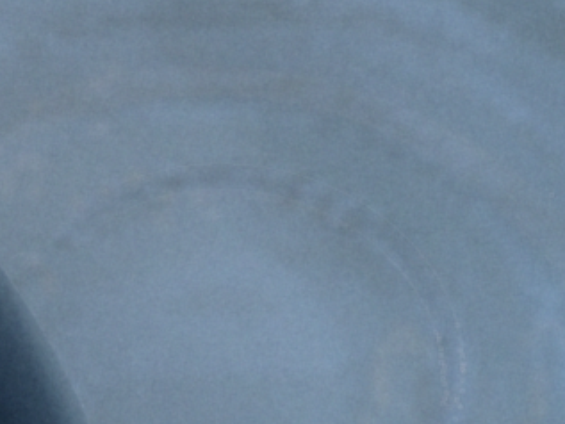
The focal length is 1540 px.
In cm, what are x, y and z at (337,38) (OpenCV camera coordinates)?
(0.6, -1.8, 16.4)

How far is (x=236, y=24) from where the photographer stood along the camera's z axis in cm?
16.4

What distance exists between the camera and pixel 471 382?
0.185 meters

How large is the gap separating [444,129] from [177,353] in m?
0.043

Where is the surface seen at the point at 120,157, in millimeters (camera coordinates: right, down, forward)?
(-18, -6, 174)

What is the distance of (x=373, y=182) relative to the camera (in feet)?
0.571

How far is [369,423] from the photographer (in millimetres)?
190

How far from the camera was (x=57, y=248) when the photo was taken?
18.1 centimetres

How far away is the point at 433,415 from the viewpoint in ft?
0.619

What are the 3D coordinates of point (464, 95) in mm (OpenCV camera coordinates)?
(19, -12, 167)

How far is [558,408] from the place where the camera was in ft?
0.605

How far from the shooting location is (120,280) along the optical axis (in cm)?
18.3

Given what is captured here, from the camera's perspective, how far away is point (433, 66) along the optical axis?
0.541 ft
